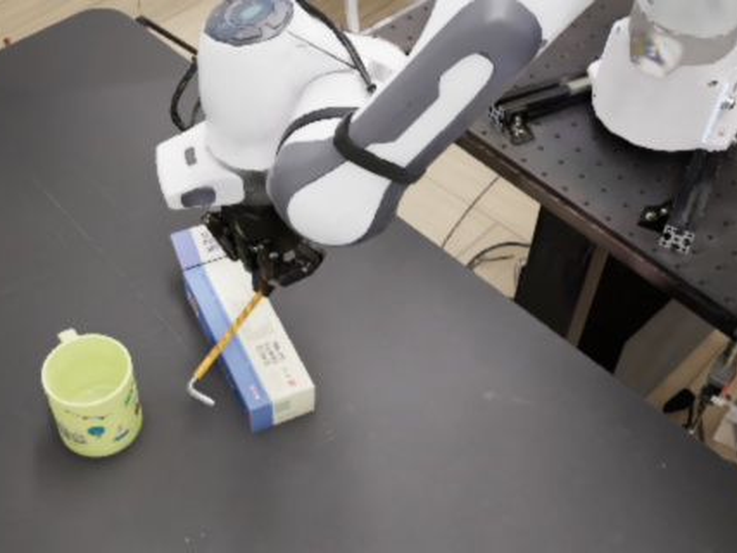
What's the 3D distance pixel (349, 125) to pixel (358, 268), in inches?
=> 20.2 inches
Find the distance between the yellow green mug near (94, 394) and the camera. Measure in inches.
=> 42.9 inches
What distance is pixel (83, 18) from the camera at, in inches?
=> 60.1 inches
Depth comparison between pixel (525, 7) and pixel (403, 343): which is farther?
=> pixel (403, 343)
